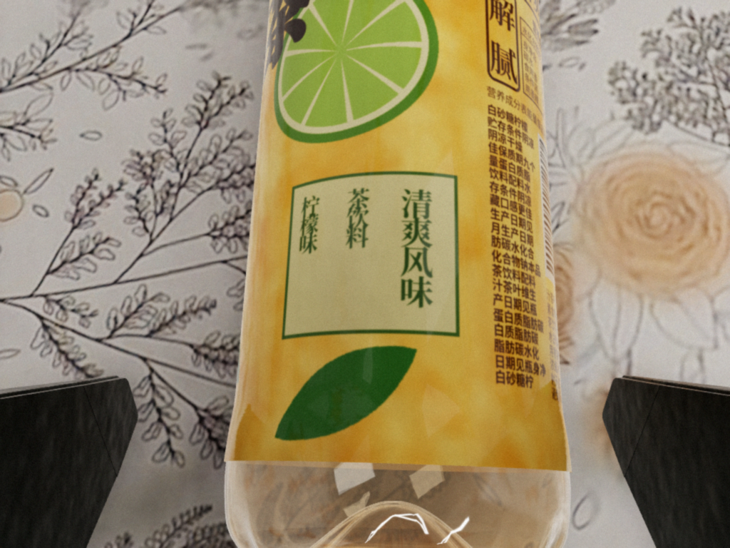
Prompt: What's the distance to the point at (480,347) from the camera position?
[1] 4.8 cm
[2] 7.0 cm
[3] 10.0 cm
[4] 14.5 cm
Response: [3] 10.0 cm

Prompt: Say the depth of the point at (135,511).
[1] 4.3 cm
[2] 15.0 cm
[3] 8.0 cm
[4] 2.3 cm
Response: [2] 15.0 cm

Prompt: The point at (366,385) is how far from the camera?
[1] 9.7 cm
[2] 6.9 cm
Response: [1] 9.7 cm

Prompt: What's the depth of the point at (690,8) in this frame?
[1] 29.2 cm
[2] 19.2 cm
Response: [2] 19.2 cm

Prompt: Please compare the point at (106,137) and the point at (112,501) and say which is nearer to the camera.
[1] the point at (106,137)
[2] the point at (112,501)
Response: [2] the point at (112,501)

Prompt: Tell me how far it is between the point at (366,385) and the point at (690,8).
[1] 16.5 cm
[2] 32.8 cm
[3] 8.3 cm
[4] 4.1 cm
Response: [1] 16.5 cm

